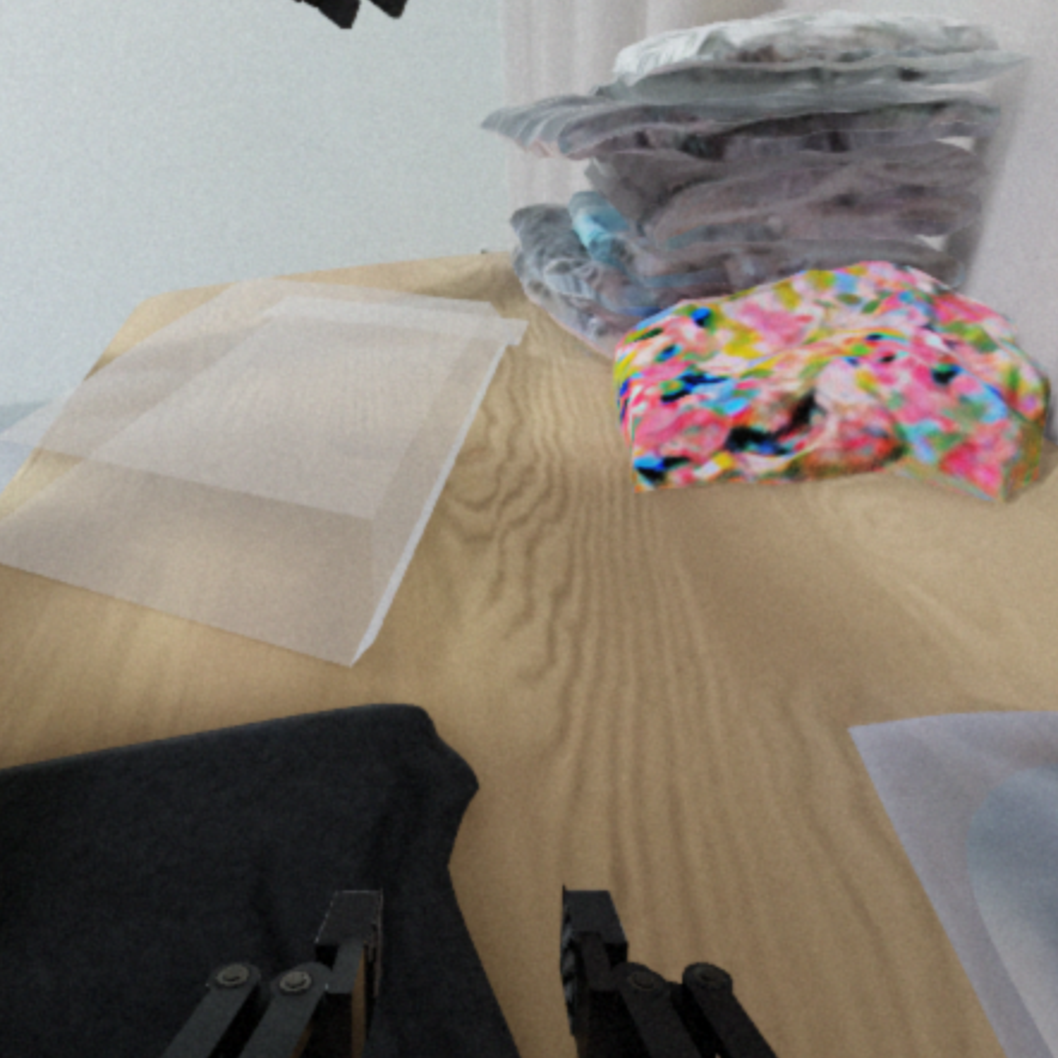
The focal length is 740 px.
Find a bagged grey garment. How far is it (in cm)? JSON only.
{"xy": [767, 135], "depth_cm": 41.7}
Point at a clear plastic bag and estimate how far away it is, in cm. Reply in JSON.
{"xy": [257, 470], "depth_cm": 35.3}
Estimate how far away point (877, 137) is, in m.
0.425
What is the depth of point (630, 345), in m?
0.466
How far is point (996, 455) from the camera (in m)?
0.371
